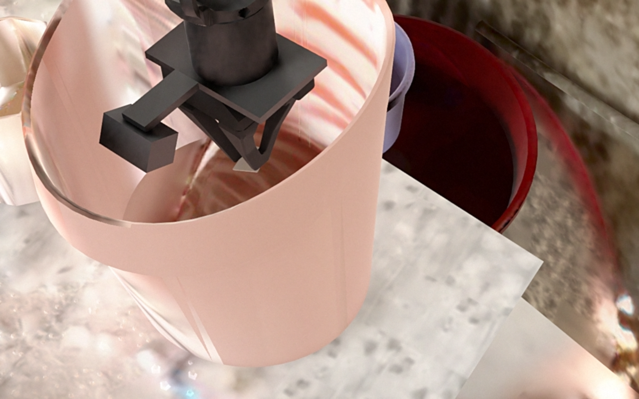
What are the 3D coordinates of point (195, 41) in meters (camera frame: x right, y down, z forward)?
(-0.077, -0.099, 0.904)

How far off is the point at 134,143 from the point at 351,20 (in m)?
0.186

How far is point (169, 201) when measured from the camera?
3.418 ft

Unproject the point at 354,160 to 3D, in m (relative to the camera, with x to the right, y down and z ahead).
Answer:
(0.022, -0.024, 0.906)

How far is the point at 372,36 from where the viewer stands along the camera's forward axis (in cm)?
96.9

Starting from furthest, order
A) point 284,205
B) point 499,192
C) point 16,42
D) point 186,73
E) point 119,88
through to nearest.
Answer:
point 499,192 → point 16,42 → point 119,88 → point 186,73 → point 284,205

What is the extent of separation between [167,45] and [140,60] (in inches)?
2.53

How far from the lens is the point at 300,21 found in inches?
39.88

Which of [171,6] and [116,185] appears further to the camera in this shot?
[116,185]

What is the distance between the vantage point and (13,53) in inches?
43.38

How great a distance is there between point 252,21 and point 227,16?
0.020 metres

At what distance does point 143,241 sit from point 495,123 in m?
0.882

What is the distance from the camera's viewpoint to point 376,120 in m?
0.919

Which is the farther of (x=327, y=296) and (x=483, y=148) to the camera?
(x=483, y=148)

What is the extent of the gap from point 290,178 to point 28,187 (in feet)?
0.943

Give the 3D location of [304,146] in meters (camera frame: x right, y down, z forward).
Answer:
(-0.011, -0.040, 1.079)

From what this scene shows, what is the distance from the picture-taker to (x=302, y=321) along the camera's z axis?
0.978 meters

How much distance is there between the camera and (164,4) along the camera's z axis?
1001 millimetres

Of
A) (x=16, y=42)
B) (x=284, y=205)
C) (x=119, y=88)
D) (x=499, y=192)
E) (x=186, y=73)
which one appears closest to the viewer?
(x=284, y=205)

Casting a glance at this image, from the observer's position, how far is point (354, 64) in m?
1.000

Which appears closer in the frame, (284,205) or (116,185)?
(284,205)

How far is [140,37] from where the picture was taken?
3.290ft

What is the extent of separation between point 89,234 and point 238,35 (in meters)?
0.154
